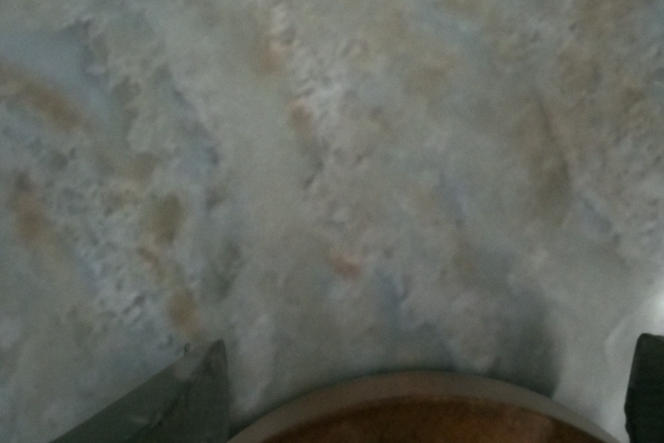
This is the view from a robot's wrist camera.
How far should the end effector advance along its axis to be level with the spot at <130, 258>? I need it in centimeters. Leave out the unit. 1.8
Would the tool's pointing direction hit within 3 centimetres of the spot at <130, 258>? no
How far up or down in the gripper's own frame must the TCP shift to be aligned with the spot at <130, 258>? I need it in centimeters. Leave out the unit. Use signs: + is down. -1.0
